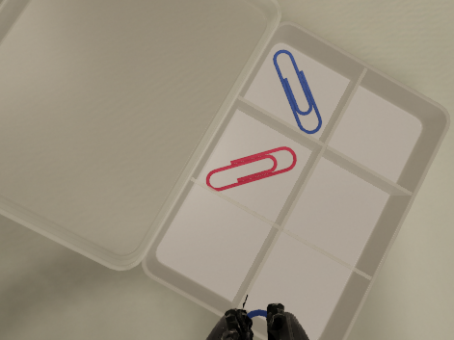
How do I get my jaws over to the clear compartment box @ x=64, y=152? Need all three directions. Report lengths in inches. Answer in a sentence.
Head 2.0 inches to the left, 0.5 inches up and 2.0 inches forward.
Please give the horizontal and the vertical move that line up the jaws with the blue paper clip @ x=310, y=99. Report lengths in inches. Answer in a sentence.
It needs 0.6 inches to the right and 0.7 inches up.
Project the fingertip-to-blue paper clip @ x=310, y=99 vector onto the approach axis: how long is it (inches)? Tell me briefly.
Something like 3.0 inches.
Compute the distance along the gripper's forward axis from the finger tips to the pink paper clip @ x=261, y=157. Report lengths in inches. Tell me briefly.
Around 2.6 inches forward.
